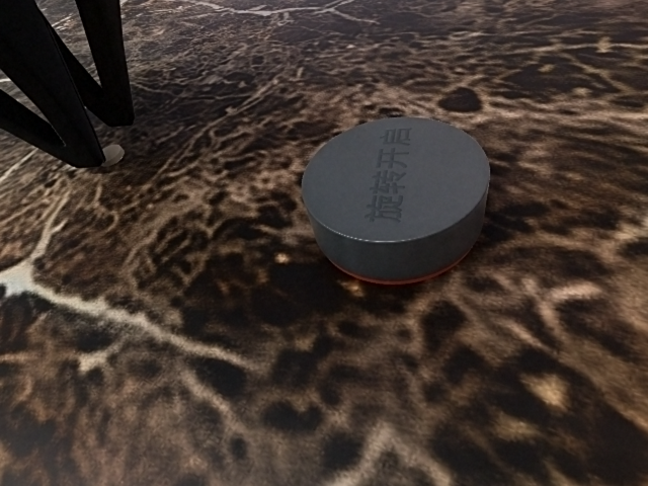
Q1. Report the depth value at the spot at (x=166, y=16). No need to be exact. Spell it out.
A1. thirty centimetres

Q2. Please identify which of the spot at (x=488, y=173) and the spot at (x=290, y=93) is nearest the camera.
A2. the spot at (x=488, y=173)

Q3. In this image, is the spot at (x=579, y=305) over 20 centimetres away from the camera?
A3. no

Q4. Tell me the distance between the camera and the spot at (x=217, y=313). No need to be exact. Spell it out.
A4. eleven centimetres

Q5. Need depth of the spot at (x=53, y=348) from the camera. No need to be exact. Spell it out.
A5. eleven centimetres

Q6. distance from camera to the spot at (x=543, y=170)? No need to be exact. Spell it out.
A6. twelve centimetres

